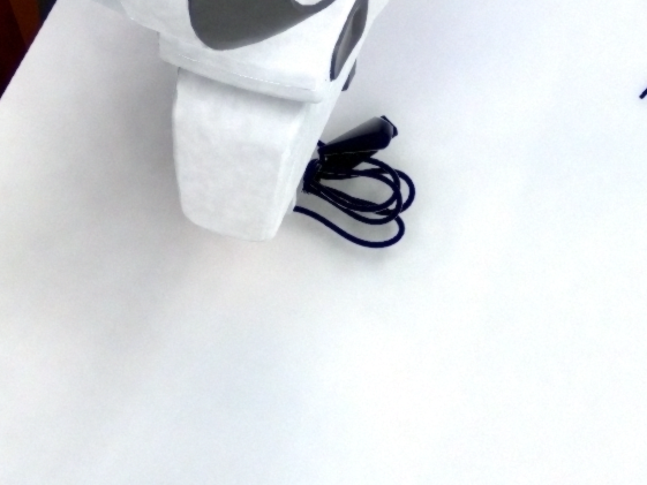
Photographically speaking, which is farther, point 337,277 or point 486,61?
point 486,61

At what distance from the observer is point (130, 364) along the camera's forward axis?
743mm

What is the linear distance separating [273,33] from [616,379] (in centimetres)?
28.1

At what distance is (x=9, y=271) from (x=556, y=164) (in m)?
0.259

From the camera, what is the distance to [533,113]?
2.724 ft

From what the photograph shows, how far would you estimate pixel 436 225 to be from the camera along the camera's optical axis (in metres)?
0.791

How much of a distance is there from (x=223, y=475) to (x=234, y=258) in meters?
0.109

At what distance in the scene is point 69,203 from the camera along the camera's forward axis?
2.593ft

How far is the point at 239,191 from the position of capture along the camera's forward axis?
64.1 cm

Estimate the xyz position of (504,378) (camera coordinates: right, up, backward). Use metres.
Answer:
(0.078, -0.059, -0.745)

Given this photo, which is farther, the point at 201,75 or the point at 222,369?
the point at 222,369

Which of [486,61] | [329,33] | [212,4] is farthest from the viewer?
[486,61]

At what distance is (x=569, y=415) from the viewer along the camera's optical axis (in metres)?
0.736

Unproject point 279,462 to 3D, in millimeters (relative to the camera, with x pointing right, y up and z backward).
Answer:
(-18, -92, -718)

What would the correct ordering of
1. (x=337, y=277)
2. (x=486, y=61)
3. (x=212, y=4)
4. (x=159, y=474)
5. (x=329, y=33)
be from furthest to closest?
(x=486, y=61)
(x=337, y=277)
(x=159, y=474)
(x=329, y=33)
(x=212, y=4)

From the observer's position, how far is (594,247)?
2.581ft

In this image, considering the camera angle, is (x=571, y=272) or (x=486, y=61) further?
(x=486, y=61)

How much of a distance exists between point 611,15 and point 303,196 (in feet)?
0.634

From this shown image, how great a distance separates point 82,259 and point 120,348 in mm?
51

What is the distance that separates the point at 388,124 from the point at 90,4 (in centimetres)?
17.9

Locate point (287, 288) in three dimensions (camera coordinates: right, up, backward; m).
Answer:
(-0.016, -0.021, -0.768)

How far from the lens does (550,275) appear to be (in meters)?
0.777

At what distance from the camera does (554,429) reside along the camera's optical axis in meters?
0.732
